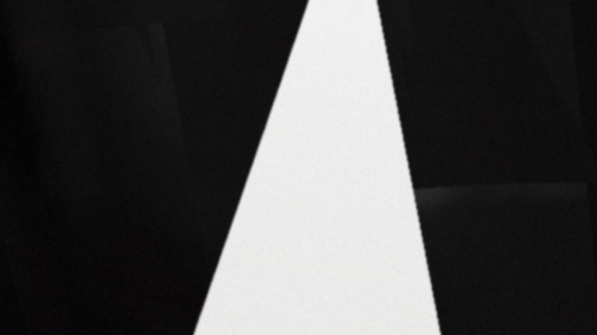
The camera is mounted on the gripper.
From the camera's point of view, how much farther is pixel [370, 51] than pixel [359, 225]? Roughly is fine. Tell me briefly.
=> 15 cm farther.
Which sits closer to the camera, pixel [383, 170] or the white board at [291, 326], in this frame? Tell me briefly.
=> Closer: the white board at [291, 326]
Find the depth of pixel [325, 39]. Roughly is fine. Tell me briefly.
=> About 30 cm.
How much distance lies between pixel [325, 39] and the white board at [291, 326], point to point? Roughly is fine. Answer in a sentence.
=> That's roughly 20 cm.
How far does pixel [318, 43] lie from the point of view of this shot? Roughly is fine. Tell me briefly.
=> 29 cm or so.
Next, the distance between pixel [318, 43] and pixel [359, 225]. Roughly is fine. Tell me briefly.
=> 15 cm or so.
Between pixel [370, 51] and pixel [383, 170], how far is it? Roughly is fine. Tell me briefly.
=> roughly 12 cm
